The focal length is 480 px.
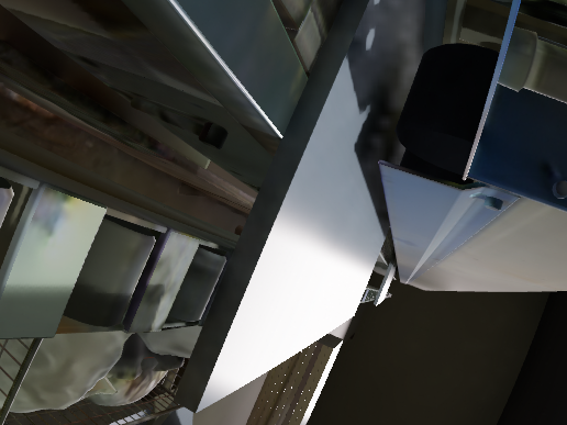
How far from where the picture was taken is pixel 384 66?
0.736 feet

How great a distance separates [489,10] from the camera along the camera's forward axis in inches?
17.05

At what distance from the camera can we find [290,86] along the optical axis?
5.85 inches

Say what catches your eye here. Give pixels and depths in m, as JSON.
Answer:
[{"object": "white panel", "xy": [340, 198], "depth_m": 0.242}]

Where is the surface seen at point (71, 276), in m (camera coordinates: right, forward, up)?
(-0.043, 0.092, -0.014)

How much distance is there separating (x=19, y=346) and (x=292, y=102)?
194 mm

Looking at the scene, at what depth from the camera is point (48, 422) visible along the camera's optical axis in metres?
0.406

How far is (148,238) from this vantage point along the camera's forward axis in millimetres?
109

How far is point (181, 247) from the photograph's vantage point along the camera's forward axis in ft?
0.435

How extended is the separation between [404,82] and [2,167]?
0.282 m

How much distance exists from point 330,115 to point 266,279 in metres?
0.063

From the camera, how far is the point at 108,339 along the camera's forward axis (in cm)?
24.5

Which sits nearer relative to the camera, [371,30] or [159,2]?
[159,2]

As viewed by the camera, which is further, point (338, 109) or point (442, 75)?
point (442, 75)

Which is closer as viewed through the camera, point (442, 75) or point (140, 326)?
point (140, 326)

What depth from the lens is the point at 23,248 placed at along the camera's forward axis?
7.6 centimetres

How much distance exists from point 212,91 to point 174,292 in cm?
6.0

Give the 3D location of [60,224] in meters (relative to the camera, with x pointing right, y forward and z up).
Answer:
(-0.041, 0.083, -0.003)
